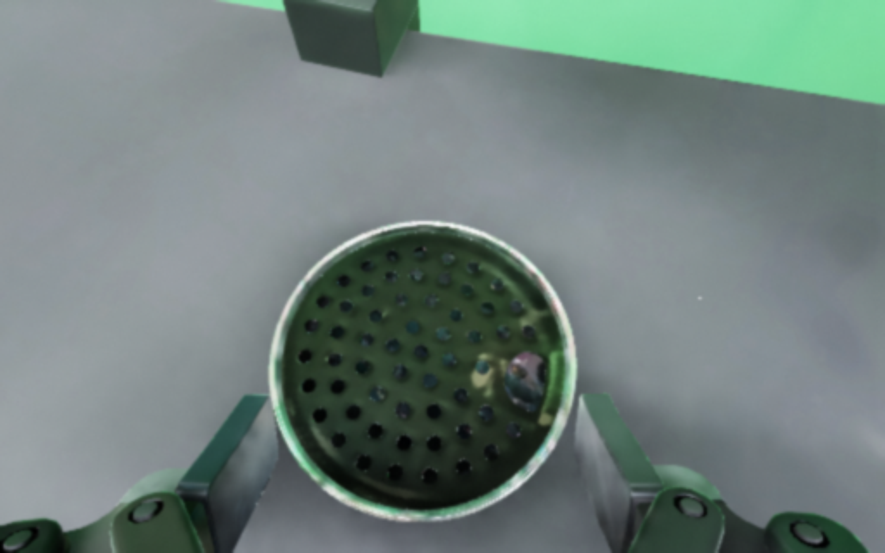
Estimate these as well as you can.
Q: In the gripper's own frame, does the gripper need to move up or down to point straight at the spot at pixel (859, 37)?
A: up
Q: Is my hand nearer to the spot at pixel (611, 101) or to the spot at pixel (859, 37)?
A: spot at pixel (611, 101)
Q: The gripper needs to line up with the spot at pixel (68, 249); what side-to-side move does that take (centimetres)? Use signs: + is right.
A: -15.0
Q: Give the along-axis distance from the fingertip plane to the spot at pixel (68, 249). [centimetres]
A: 6.1
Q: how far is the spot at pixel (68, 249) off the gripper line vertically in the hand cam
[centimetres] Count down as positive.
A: -3.2
